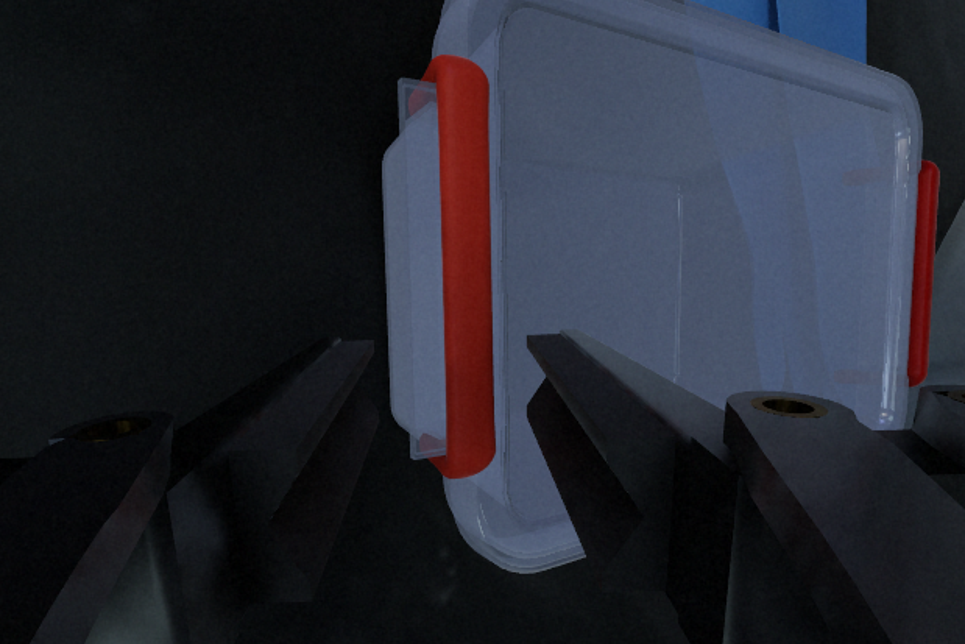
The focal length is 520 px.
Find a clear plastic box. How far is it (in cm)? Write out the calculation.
Pixel: (465, 426)
Edge pixels: (454, 54), (463, 478)
Apparent size = √((463 - 454)² + (478 - 54)²) = 424 px
Actual size ≈ 8.5 cm
Distance = focal length · actual size / apparent size = 520 · 8.5 / 424 = 10.4 cm
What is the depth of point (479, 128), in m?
0.105
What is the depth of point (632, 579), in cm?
6.1
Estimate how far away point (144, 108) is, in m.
0.164
